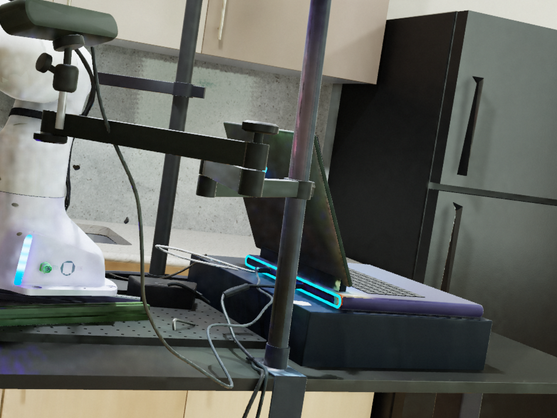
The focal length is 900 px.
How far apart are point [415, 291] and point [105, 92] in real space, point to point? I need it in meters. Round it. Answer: 1.7 m.
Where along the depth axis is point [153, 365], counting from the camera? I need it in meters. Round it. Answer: 1.2 m.
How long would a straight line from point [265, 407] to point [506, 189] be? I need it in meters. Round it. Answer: 1.0 m.
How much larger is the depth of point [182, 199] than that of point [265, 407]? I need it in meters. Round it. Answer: 0.5 m.
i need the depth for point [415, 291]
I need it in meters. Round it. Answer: 1.6 m.
